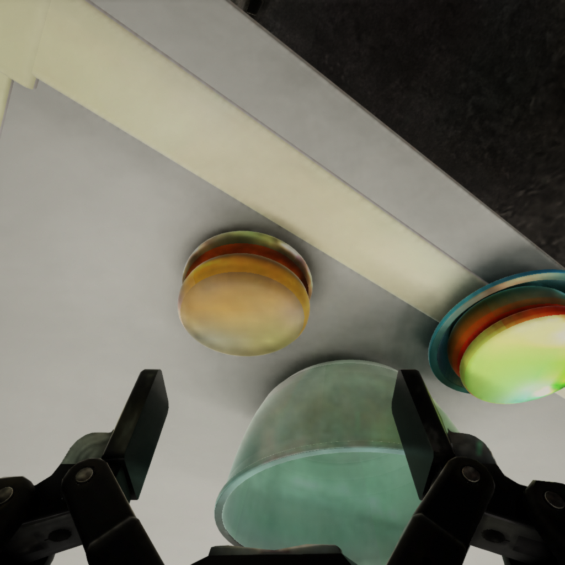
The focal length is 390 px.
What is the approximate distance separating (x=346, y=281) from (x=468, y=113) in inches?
35.20

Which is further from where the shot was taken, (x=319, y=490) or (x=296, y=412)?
(x=319, y=490)

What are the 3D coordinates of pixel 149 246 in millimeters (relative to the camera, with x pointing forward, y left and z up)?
(203, 69, 19)

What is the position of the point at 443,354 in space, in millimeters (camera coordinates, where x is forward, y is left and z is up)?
(239, -99, -44)

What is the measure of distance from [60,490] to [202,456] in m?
0.251

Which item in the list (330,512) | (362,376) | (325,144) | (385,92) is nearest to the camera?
(325,144)

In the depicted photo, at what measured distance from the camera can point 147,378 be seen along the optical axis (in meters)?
0.136

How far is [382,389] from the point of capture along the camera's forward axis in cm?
21.5

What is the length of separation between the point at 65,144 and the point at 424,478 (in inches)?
7.45

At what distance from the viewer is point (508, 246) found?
0.673ft

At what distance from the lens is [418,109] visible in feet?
2.975

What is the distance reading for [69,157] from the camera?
174 mm

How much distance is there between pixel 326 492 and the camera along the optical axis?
0.300m

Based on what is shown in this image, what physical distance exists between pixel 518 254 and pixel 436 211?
0.057 m

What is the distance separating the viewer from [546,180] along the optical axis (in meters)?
1.017

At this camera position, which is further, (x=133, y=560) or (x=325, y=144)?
(x=325, y=144)

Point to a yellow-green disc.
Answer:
(519, 374)

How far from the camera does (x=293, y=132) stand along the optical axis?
168 millimetres
